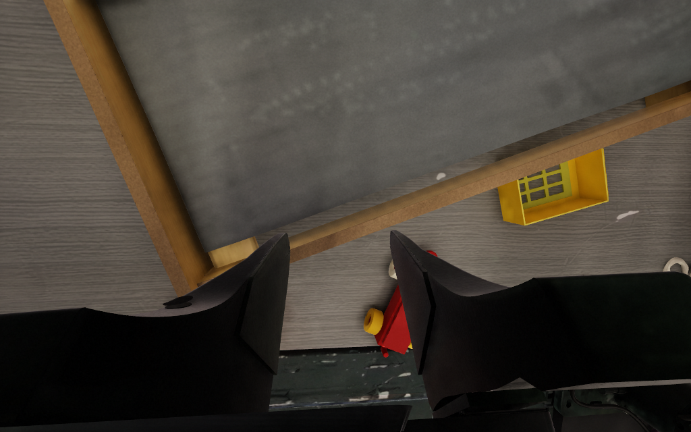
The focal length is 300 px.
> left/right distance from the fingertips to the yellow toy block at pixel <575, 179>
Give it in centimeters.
right 27 cm
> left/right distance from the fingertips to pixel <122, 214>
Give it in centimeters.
left 21 cm
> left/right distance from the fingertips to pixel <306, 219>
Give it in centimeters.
left 3 cm
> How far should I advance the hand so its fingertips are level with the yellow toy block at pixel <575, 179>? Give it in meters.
0.14 m
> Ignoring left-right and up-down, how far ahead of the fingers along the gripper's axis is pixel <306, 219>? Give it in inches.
4 in
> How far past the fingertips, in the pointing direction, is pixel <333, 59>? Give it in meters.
0.14 m
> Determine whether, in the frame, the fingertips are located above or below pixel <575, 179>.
below
